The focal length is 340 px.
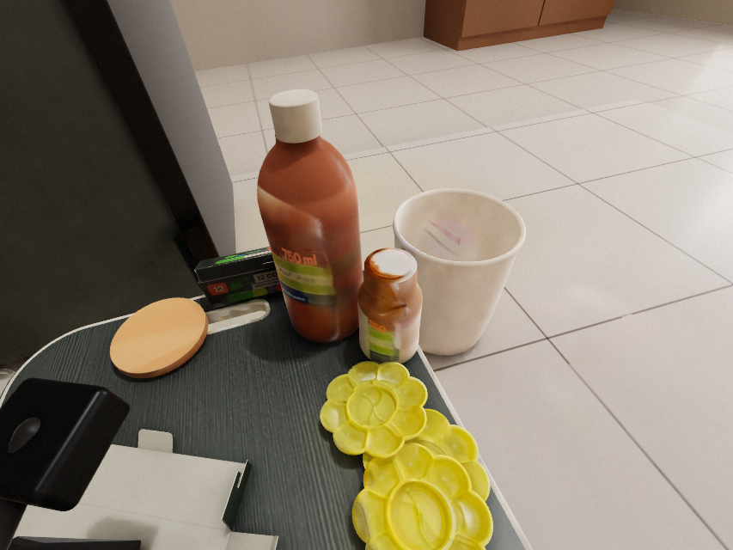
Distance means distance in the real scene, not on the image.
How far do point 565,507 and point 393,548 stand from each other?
1.164 feet

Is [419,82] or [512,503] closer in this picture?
[512,503]

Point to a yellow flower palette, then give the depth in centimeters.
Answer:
(353, 403), 27.5 centimeters

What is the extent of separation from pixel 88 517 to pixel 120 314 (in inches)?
17.68

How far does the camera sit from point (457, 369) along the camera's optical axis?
584mm

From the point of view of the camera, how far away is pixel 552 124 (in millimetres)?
1272

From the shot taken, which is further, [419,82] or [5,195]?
[419,82]

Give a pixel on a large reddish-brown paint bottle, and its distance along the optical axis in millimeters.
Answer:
(317,235), 234 millimeters

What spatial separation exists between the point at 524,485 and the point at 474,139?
1064 mm

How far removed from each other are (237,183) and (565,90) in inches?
55.63

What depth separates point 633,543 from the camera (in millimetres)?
421

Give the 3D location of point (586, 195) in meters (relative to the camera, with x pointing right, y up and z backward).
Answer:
(0.569, 0.208, -0.940)

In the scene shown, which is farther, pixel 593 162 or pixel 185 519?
pixel 593 162

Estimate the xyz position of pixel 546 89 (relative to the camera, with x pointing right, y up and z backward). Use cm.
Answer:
(76.6, 79.6, -153.3)

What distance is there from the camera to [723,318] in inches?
25.54

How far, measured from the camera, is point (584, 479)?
18.42 inches

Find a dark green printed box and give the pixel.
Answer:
(249, 278)

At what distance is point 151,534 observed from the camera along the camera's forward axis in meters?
0.22

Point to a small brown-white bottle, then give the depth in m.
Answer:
[384,308], 0.259 m

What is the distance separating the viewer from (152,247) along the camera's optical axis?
1.729 ft

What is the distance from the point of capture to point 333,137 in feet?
4.22
